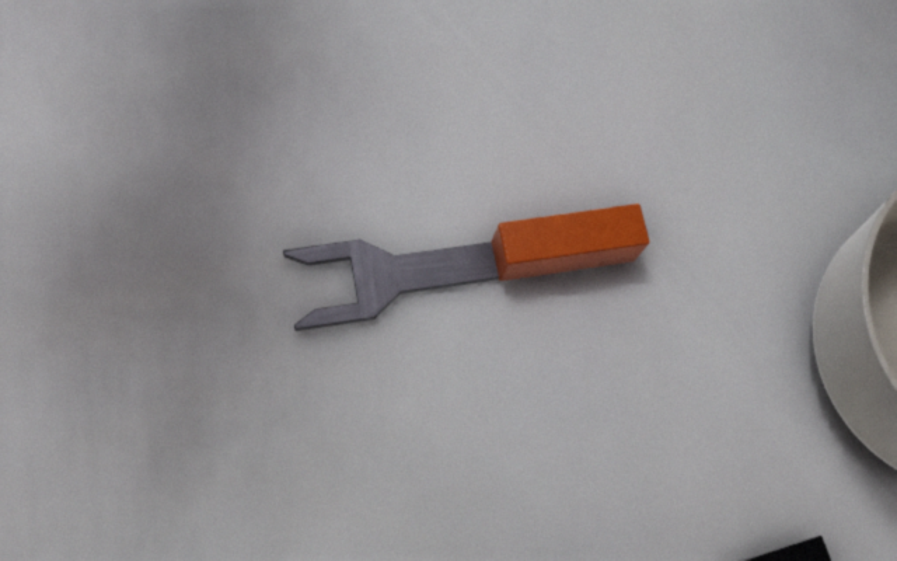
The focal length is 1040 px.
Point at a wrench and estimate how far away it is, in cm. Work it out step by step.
Position in the image: (474, 264)
Edge pixels: (354, 281), (648, 239)
Size in the image = √((648 - 354)² + (281 - 239)²) = 297 px
Physical size ≈ 10.6 cm
Distance from the camera = focal length · physical size / size in the image = 1040 · 10.6 / 297 = 37.1 cm
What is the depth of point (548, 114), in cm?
40.3
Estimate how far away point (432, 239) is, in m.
0.381
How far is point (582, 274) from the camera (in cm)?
38.3
